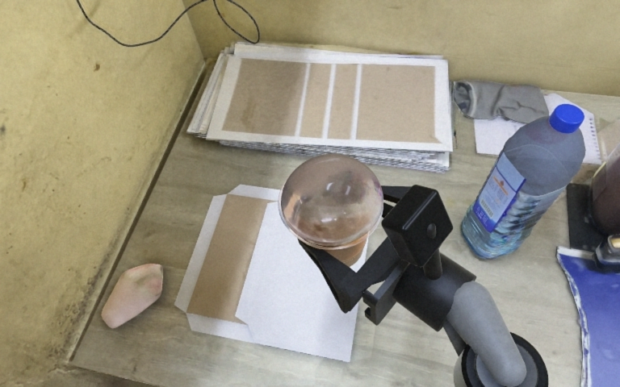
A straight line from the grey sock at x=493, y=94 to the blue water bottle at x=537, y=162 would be 38 centimeters long.
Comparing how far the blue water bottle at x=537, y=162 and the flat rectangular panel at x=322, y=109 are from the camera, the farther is the flat rectangular panel.
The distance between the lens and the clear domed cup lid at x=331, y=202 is 33 centimeters.
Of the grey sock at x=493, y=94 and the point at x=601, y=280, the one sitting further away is the grey sock at x=493, y=94.
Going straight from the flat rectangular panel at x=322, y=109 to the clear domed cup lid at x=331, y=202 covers 46 centimeters.
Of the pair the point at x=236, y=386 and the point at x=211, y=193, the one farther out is the point at x=211, y=193.
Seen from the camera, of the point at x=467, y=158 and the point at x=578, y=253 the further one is the point at x=467, y=158.
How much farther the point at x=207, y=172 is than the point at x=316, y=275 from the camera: 12 centimeters.
